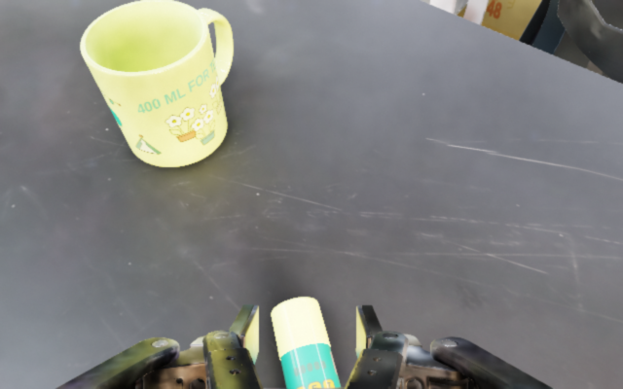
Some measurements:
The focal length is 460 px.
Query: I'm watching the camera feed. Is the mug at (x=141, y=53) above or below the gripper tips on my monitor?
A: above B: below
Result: A
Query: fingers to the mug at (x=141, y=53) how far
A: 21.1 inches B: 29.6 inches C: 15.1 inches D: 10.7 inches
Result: D
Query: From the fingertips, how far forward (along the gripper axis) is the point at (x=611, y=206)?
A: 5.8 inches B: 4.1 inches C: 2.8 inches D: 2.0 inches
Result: A
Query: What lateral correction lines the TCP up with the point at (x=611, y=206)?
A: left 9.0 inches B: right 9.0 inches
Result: B
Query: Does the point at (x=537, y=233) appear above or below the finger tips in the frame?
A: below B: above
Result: B
